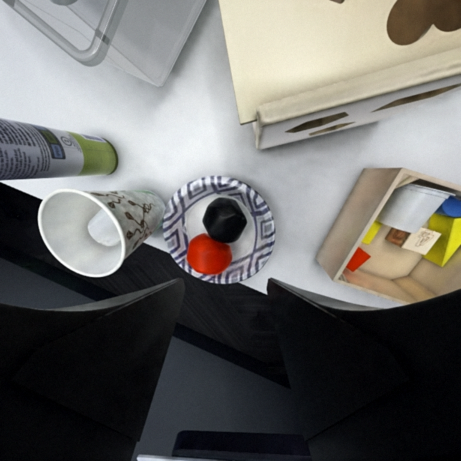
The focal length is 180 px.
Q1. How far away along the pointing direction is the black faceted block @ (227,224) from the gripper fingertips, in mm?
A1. 97 millimeters

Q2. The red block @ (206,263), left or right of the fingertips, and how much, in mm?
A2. Left 26 millimeters

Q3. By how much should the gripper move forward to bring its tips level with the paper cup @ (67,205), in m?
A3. 0.088 meters

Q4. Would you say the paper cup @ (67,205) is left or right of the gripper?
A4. Left

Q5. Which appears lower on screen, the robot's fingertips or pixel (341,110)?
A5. The robot's fingertips

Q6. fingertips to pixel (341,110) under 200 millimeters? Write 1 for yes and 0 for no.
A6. 1

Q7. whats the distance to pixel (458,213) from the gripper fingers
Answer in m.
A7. 0.269 meters

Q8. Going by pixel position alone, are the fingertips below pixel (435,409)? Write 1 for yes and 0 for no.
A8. 0

